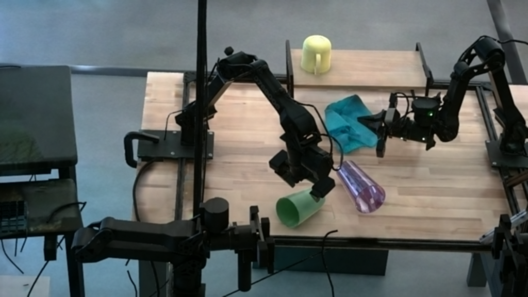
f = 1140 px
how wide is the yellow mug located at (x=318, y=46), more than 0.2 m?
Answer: Nope
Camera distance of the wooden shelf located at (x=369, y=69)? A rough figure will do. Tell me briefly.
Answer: Estimated at 3.4 m.
